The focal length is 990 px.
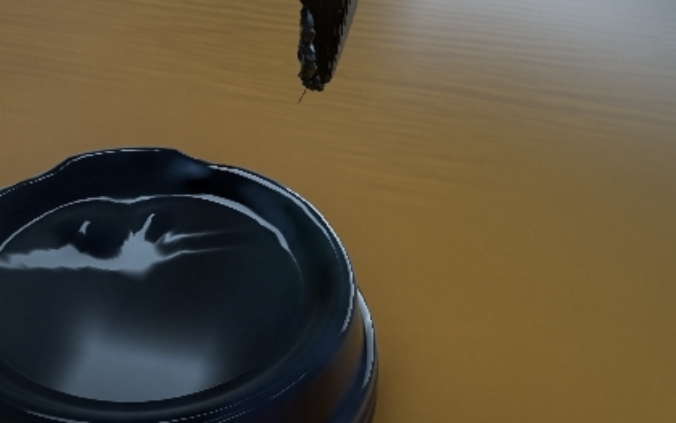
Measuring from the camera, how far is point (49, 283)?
16.4 centimetres

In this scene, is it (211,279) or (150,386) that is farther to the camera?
(211,279)

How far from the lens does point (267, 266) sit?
172 mm

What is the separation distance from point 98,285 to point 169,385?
2.6 centimetres

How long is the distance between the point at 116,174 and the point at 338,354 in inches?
2.37

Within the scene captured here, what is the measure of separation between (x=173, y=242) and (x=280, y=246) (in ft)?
0.063

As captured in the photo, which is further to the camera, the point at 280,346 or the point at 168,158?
the point at 168,158

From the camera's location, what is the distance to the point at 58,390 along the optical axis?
0.145 metres

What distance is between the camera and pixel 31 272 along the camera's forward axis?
16.6 cm

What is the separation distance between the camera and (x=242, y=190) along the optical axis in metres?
0.186

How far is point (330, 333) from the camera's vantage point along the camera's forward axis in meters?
0.154

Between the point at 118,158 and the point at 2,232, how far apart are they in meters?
0.026

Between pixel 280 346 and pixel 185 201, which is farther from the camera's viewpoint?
pixel 185 201

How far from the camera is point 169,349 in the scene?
0.154 metres

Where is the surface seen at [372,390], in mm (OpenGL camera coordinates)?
(6, -30, -167)

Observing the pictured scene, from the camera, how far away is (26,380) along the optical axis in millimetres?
146

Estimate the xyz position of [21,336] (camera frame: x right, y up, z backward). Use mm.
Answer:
(-49, -20, -153)

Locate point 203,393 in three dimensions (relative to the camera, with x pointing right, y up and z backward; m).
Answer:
(-0.020, -0.027, -0.147)

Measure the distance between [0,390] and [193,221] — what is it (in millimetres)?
52

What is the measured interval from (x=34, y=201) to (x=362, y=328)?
64mm

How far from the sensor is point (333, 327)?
156mm
